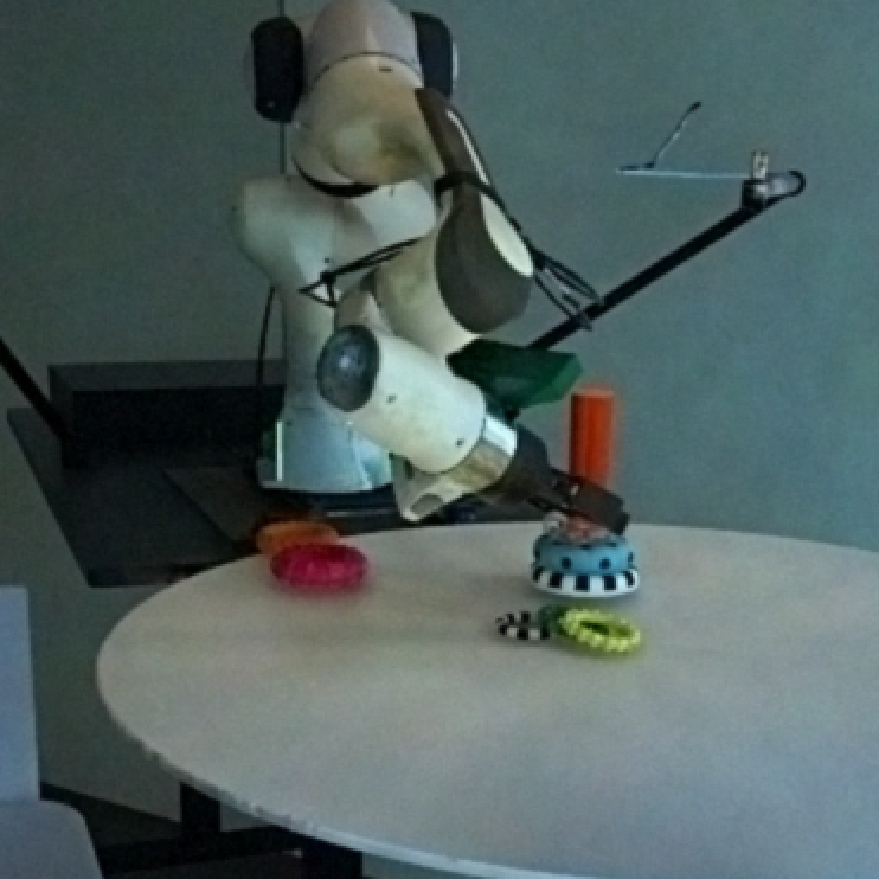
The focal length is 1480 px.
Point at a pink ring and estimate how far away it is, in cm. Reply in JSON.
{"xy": [337, 572], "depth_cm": 143.5}
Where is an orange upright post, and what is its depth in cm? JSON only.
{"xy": [586, 413], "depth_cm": 138.8}
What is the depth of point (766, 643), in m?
1.295
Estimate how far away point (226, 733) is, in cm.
107.9
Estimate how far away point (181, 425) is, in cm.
246.3
